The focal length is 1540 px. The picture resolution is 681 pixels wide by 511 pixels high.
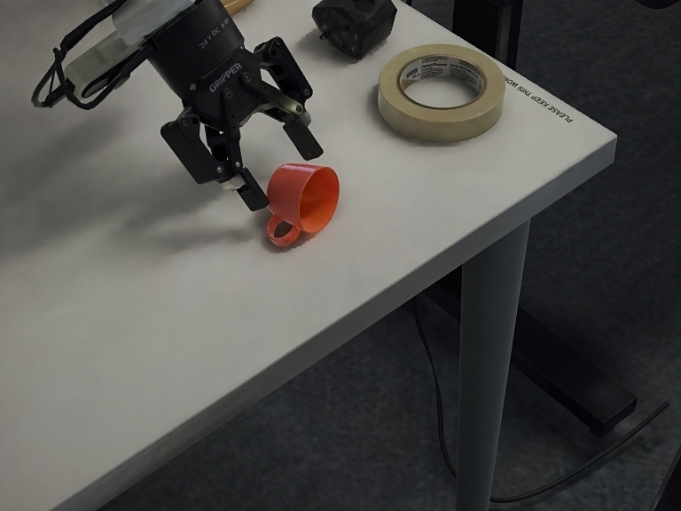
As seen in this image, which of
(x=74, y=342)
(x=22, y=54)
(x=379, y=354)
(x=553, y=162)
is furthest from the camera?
(x=379, y=354)

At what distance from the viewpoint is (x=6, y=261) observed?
1.277 meters

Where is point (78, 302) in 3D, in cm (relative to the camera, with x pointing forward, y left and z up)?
(124.2, 21.2, -3.8)

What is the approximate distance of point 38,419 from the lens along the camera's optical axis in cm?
115.6

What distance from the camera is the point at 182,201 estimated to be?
1.328m

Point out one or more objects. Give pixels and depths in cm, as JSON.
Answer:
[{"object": "orange-red cup", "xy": [288, 194], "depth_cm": 126.9}]

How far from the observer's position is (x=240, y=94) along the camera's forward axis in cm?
127.1

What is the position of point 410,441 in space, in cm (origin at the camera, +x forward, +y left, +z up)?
(207.3, -9.4, -25.0)

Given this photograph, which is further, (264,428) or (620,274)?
(620,274)

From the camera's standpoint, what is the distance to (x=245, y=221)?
1.310 m

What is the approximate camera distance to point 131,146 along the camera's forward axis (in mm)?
1381

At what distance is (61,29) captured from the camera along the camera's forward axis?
150.8cm

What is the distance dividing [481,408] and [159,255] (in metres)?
0.506

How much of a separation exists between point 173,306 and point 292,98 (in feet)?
0.694

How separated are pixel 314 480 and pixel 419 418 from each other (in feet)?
0.581

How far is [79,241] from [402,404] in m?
0.907

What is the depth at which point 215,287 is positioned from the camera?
4.111ft

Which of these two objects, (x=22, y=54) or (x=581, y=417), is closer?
(x=22, y=54)
